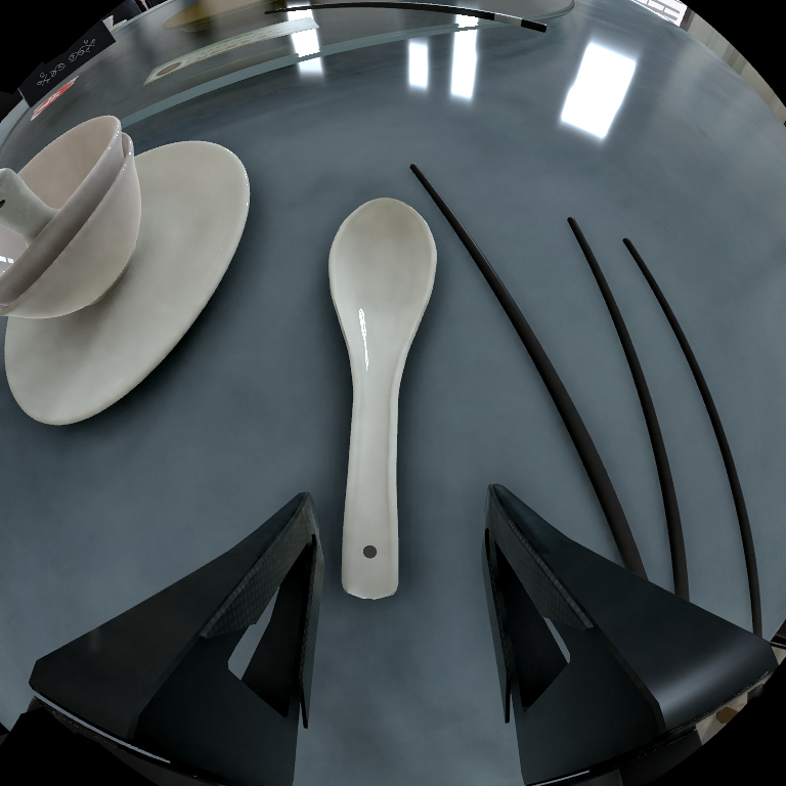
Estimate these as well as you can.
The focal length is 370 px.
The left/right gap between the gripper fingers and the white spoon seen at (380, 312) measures 0.6 cm to the left.
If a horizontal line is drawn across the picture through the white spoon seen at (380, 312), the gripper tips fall below it.
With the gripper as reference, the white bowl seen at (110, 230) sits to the left.
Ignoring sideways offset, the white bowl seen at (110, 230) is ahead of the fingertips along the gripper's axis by 6.0 cm.
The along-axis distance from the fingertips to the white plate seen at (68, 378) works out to 5.1 cm.
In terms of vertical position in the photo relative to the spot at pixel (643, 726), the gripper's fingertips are further up.
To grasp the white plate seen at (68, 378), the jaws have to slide left.
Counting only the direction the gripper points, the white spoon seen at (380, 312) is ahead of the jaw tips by 6.9 cm.
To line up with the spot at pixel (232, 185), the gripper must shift left.
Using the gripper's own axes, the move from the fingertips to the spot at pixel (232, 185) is 8.1 cm to the left, 9.6 cm up and 11.1 cm forward.
